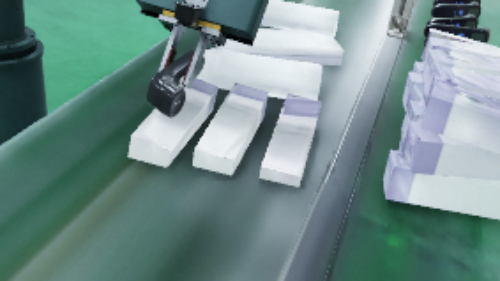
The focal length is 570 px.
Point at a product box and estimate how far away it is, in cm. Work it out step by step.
Location: (288, 131)
Edge pixels: (272, 134), (310, 145)
Size in pixels = sqrt((310 - 272)^2 + (145 - 134)^2) = 40 px
True size: about 5.1 cm
Distance = focal length * true size / size in pixels = 570 * 5.1 / 40 = 72.7 cm
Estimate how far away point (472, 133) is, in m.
0.656
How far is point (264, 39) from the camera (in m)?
1.006
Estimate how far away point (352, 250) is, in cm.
60.3
